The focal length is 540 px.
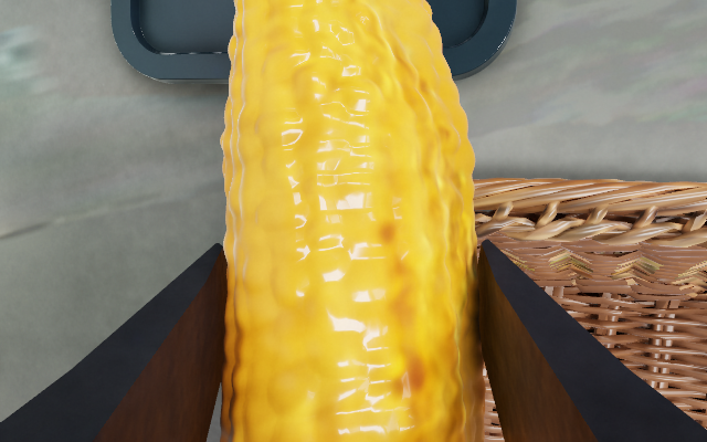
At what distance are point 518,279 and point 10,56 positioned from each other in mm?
253

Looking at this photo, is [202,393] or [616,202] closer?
[202,393]

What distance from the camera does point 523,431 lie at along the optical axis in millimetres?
82

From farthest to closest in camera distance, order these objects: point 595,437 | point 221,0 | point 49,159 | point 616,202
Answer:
1. point 49,159
2. point 221,0
3. point 616,202
4. point 595,437

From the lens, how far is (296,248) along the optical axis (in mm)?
77

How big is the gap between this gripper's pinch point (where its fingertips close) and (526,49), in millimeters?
130

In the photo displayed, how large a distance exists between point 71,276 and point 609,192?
0.740ft

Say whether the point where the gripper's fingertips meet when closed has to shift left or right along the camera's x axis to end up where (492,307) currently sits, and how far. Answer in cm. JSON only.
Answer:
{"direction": "right", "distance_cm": 2.3}

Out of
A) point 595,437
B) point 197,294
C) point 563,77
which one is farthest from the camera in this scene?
point 563,77

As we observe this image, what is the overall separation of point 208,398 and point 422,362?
0.04 metres

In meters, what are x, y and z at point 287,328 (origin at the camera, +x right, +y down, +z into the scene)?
(-0.009, 0.015, 0.077)

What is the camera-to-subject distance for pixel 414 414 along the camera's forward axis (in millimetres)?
78

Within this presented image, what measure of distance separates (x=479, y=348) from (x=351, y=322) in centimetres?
3.5

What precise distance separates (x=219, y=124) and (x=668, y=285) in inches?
6.94

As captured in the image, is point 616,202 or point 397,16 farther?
point 616,202

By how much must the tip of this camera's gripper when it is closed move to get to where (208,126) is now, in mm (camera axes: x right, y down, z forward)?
(-61, -46, 121)

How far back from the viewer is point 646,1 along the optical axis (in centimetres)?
18.5

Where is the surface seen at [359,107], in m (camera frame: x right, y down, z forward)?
(0.001, -0.017, 0.080)

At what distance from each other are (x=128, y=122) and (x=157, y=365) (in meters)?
0.18

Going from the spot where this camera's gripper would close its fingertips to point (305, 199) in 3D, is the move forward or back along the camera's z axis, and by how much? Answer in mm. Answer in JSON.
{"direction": "back", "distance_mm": 26}

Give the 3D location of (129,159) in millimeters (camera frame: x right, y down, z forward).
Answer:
(-97, -27, 234)

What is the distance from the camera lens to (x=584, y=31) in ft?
0.62

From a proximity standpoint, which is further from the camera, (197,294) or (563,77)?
(563,77)

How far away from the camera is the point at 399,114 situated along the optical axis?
0.274 feet

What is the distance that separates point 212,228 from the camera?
0.749ft

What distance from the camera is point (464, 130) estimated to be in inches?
4.00

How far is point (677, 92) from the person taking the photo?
0.607ft
